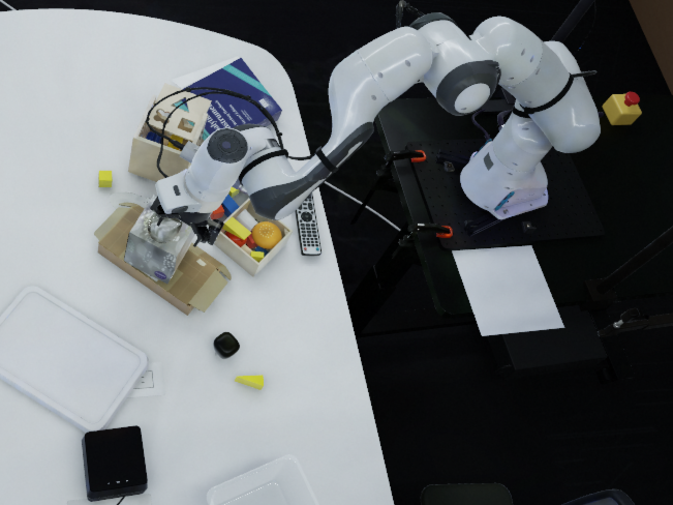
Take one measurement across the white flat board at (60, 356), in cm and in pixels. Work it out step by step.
Physical size ≈ 20.6 cm
Edge pixels: (34, 399), (86, 316)
Size in the image = √((86 − 34)² + (399 − 316)²) = 98 px
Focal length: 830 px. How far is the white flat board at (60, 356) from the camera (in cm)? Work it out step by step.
Distance = focal length × physical size ÷ size in the image = 830 × 20.6 ÷ 98 = 174.5 cm
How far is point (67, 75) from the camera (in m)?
2.10
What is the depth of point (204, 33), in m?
2.27
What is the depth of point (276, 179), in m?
1.48
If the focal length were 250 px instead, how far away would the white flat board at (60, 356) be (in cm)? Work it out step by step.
Distance = focal length × physical size ÷ size in the image = 250 × 20.6 ÷ 98 = 52.6 cm
